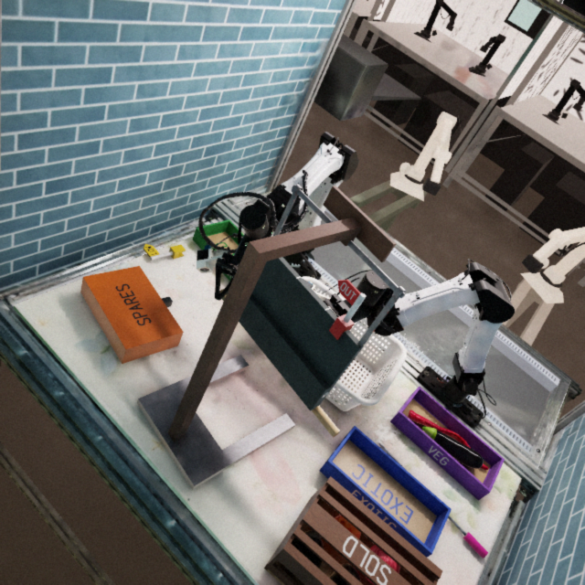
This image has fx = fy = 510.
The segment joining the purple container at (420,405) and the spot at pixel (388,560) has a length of 19 inches.
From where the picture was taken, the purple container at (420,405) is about 53 inches away.
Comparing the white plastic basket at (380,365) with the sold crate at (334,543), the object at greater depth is the white plastic basket.
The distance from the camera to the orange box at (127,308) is 45 inches.
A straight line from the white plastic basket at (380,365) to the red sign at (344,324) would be 20 inches long.
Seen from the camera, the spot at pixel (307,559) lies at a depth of 34 inches.
